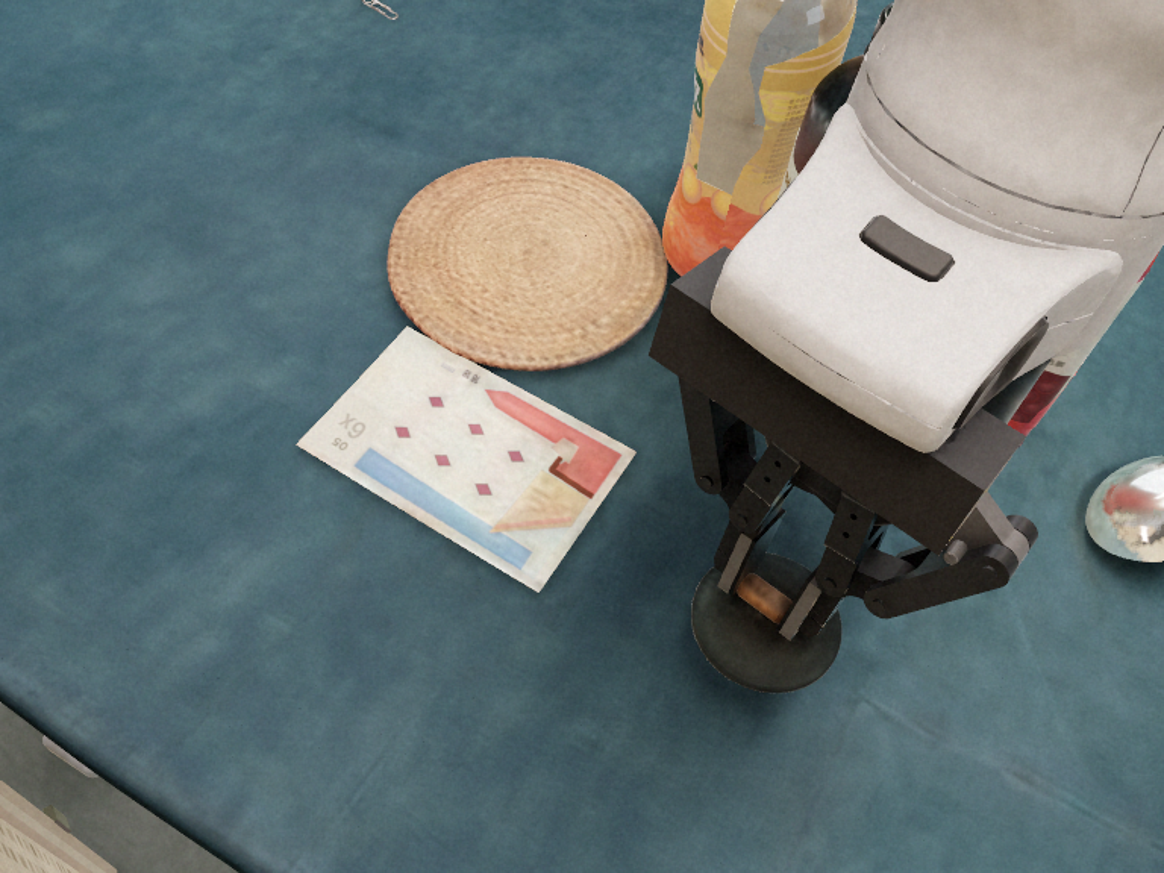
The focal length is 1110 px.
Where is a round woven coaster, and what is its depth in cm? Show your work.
Pixel: (575, 281)
Edge pixels: (388, 264), (666, 264)
Apparent span = 666 - 388 = 278 px
Physical span: about 15.4 cm
Distance = focal length * physical span / apparent span = 1110 * 15.4 / 278 = 61.5 cm
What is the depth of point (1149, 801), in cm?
48.0
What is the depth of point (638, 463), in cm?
55.6
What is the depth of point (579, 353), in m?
0.582
